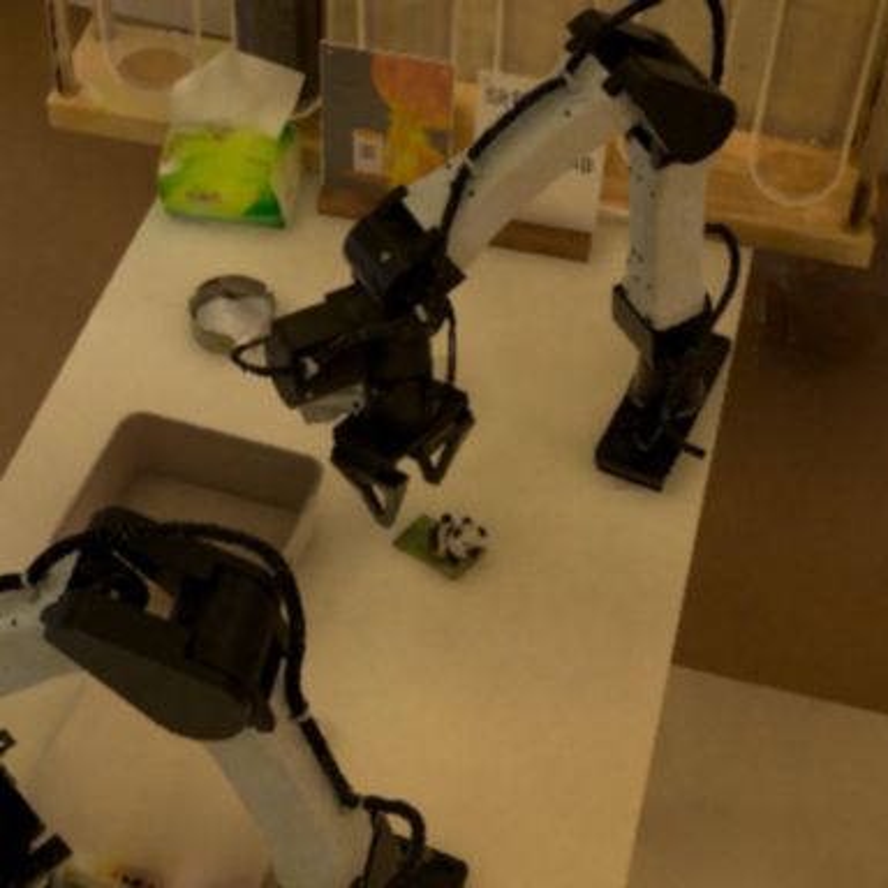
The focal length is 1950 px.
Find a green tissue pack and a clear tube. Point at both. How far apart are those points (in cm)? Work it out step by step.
Green tissue pack: at (230, 114), depth ≈ 192.1 cm
Clear tube: at (817, 49), depth ≈ 184.2 cm
Offset across the image ≈ 57.1 cm
Depth offset = 192.1 - 184.2 = 7.9 cm
Total distance = sqrt(offset across the image^2 + depth offset^2) = sqrt(57.1^2 + 7.9^2) = 57.6 cm
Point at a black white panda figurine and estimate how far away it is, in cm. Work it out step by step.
Pixel: (454, 539)
Opposite edges: (441, 556), (471, 520)
Apparent size = sqrt((471 - 441)^2 + (556 - 520)^2) = 47 px
Real size ≈ 4.2 cm
Depth = focal length * real size / apparent size = 1950 * 4.2 / 47 = 174.3 cm
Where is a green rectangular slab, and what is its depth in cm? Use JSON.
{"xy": [424, 551], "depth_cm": 169.2}
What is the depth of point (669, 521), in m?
1.746
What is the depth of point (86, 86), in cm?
201.6
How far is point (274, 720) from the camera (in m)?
1.157
